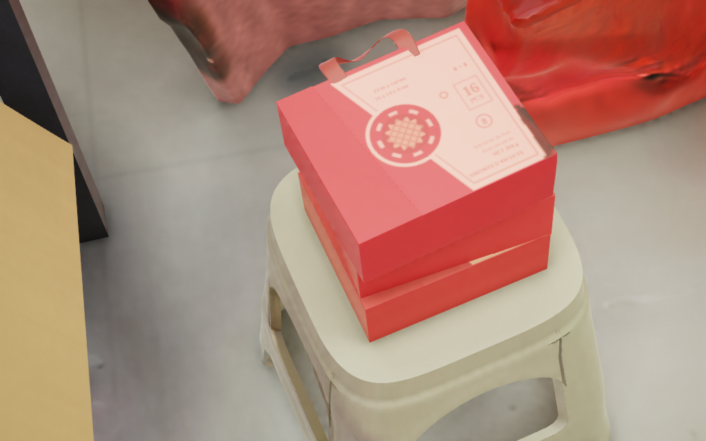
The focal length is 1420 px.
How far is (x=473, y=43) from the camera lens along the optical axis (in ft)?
3.540

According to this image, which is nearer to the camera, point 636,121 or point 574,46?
point 574,46

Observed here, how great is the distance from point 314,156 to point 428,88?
102 mm

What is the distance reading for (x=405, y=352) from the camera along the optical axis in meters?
1.140

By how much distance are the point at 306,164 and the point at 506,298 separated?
0.217 m

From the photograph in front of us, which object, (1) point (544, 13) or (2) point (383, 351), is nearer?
(2) point (383, 351)

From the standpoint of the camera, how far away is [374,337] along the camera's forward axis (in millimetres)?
1139

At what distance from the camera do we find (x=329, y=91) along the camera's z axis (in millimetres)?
1065

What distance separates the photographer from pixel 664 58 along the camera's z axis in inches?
57.27

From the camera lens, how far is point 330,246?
1.145 m

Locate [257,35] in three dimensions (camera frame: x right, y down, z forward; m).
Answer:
(-0.106, -0.205, 1.576)

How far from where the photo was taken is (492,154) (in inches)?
40.37

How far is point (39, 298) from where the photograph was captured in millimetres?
1036

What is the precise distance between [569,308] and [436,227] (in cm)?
18.8

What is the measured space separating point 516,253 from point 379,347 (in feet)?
0.439

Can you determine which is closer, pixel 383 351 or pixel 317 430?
pixel 383 351

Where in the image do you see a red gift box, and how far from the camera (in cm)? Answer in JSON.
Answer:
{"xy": [445, 119], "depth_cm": 104.4}

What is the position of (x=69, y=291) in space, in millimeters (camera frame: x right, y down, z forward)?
(-214, 53, 1071)

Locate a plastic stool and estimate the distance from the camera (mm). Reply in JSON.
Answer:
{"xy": [404, 382], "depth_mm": 1130}
